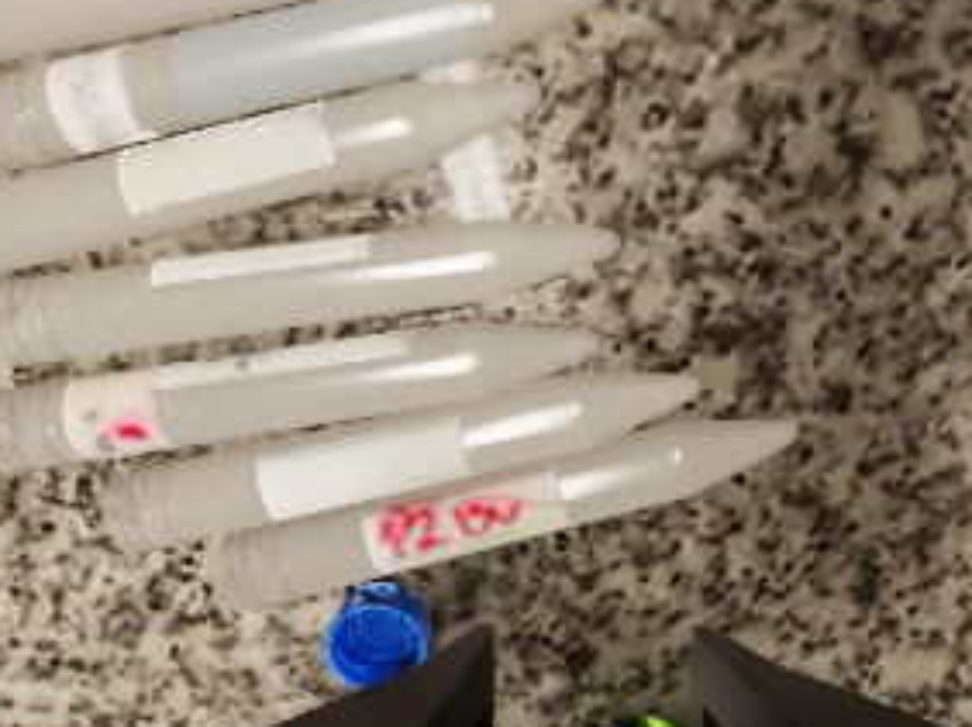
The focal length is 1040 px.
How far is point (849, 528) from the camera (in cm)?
22.2
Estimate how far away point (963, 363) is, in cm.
21.2
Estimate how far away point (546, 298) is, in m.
0.207
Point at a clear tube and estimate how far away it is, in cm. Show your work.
Location: (53, 108)
Edge pixels: (280, 10), (300, 99)
Span in pixels = sqrt((300 - 280)^2 + (99 - 10)^2) = 91 px
Real span: about 1.5 cm
Depth = focal length * real span / span in pixels = 1040 * 1.5 / 91 = 17.1 cm
